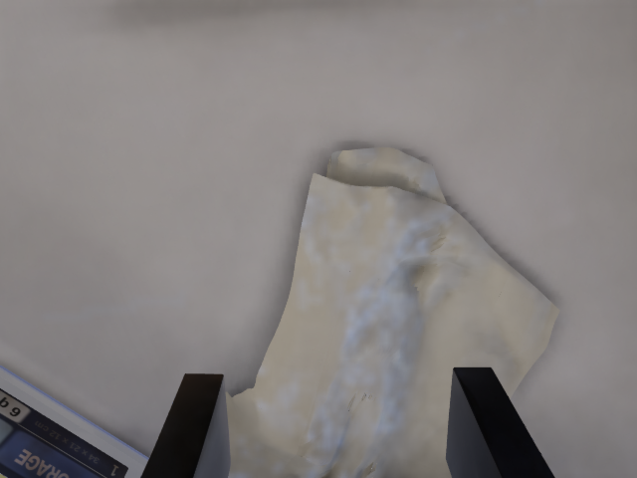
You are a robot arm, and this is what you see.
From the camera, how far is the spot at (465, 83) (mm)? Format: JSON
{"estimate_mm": 205}
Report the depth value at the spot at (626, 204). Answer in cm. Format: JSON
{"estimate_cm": 21.9}
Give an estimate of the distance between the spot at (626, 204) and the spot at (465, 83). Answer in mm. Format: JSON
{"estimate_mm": 90}
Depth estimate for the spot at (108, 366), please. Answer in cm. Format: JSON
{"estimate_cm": 24.0}
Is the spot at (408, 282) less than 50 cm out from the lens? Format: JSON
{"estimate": true}
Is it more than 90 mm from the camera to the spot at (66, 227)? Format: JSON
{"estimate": true}
